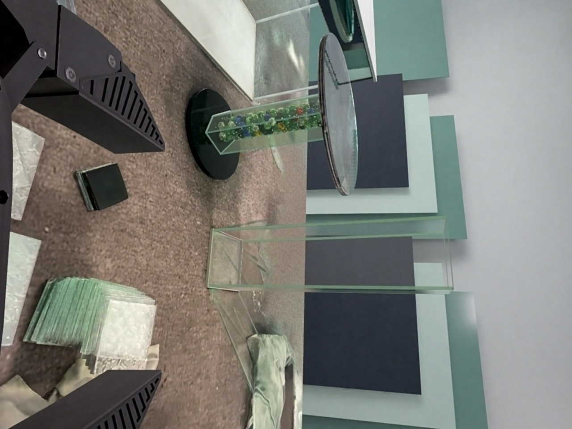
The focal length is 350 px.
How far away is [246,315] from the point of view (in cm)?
79.2

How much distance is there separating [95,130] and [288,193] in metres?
0.95

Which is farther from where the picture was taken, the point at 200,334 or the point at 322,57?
the point at 200,334

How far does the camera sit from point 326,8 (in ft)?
1.92

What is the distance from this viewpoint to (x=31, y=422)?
0.12 metres

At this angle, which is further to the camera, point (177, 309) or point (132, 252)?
point (177, 309)

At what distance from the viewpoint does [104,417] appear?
0.403ft

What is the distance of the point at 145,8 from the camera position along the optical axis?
0.55m

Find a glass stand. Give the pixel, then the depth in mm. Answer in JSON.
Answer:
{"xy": [300, 118], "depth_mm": 596}

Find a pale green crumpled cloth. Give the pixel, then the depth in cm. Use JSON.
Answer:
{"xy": [274, 363], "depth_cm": 81.5}

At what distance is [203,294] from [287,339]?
45.2 centimetres

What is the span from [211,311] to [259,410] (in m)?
0.28

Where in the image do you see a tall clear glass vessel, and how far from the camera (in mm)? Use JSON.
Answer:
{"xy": [267, 252], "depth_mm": 620}

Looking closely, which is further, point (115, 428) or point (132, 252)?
point (132, 252)

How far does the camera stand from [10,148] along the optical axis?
0.234ft

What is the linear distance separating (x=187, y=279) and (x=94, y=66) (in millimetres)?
516

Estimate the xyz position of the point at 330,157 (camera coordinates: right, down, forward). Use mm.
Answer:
(66, -85, 518)

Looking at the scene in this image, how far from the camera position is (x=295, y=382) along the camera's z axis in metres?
1.05

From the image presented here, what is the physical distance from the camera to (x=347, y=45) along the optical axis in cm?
67.4

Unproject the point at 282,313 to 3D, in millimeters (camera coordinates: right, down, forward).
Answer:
(-11, 280, 987)
